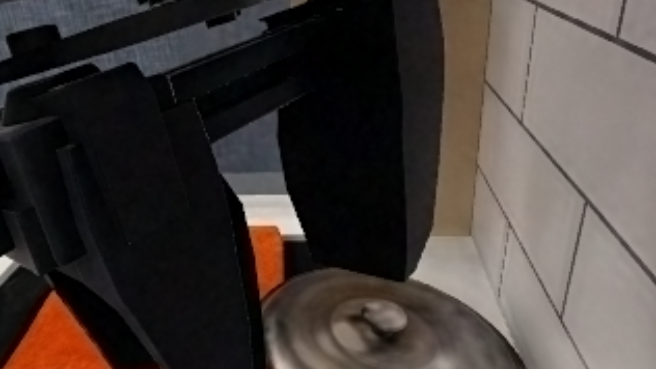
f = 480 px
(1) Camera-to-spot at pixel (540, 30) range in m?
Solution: 0.165 m.
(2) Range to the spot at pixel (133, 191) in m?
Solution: 0.041 m from the camera.
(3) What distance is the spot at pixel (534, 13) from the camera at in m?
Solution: Its depth is about 0.169 m.
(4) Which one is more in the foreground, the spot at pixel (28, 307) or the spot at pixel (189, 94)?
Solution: The spot at pixel (189, 94) is closer.
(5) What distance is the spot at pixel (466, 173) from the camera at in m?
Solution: Looks like 0.245 m.
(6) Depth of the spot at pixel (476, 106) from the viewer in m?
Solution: Roughly 0.231 m.
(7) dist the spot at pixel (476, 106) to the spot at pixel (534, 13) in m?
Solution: roughly 0.064 m
